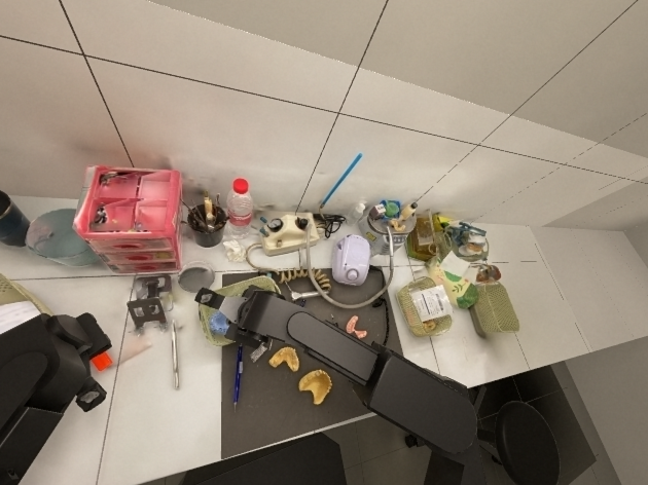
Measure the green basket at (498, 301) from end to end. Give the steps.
True span ≈ 17.4 cm
Opposite edges: (486, 283), (503, 332)
Span in the image = √((503 - 486)² + (332 - 283)²) = 52 px
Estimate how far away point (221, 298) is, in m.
0.469
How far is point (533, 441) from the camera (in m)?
1.103
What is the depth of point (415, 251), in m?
0.923
